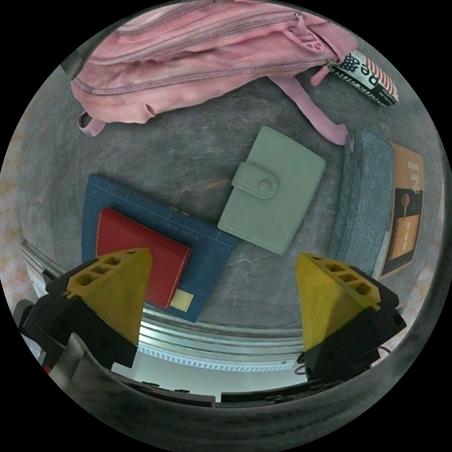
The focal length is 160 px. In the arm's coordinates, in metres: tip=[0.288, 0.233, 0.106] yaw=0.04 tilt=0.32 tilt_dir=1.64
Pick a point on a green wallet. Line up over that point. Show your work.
Green wallet: pixel (273, 202)
Where the gripper would land: (226, 235)
Offset right in the image ≈ 0.040 m
Offset up in the image ≈ 0.031 m
Image right, in the arm's axes = (cos(yaw), sin(yaw)) = (cos(0.04), sin(0.04)) = (0.999, 0.040)
Image up, in the arm's axes = (-sin(yaw), cos(yaw)) = (-0.040, 0.999)
Move = offset right · image right + offset up · image up = 0.040 · (0.999, 0.040) + 0.031 · (-0.040, 0.999) = (0.039, 0.033) m
New position = tip + move = (0.288, 0.233) + (0.039, 0.033) = (0.327, 0.266) m
Distance to move = √(0.039² + 0.033²) = 0.051 m
Lined up before moving (within 0.02 m)? 0.051 ≥ 0.02, so no
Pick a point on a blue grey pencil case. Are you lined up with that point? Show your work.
Blue grey pencil case: pixel (362, 213)
Where the gripper would land: (226, 235)
Offset right in the image ≈ 0.129 m
Offset up in the image ≈ 0.032 m
Image right, in the arm's axes = (cos(yaw), sin(yaw)) = (cos(0.04), sin(0.04)) = (0.999, 0.040)
Image up, in the arm's axes = (-sin(yaw), cos(yaw)) = (-0.040, 0.999)
Move = offset right · image right + offset up · image up = 0.129 · (0.999, 0.040) + 0.032 · (-0.040, 0.999) = (0.128, 0.037) m
New position = tip + move = (0.288, 0.233) + (0.128, 0.037) = (0.416, 0.270) m
Distance to move = √(0.128² + 0.037²) = 0.133 m
Lined up (within 0.02 m)? 0.133 ≥ 0.02, so no
